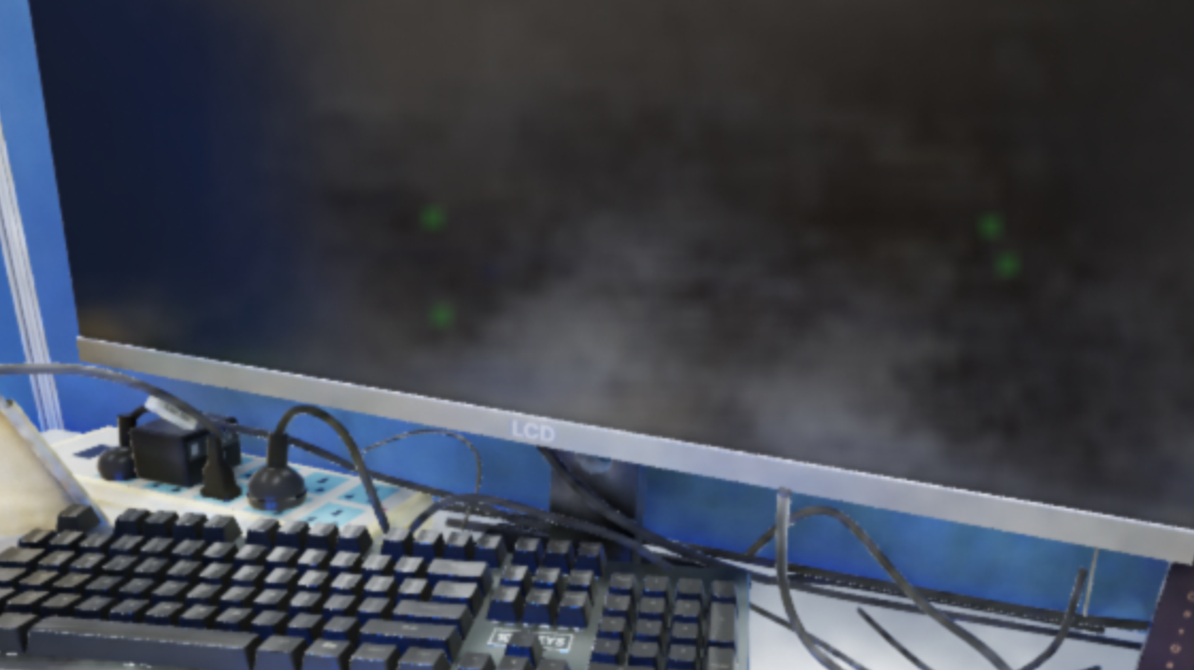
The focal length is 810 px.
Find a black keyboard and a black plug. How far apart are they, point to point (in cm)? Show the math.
Black keyboard: at (360, 645), depth ≈ 41.0 cm
Black plug: at (262, 496), depth ≈ 53.9 cm
Difference in the image plane ≈ 13.2 cm
Depth difference = 53.9 - 41.0 = 12.9 cm
Distance = √(difference in the image plane² + depth difference²) = √(13.2² + 12.9²) = 18.5 cm
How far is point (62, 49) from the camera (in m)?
0.442
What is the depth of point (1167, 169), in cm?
30.9
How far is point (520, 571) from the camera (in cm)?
46.2
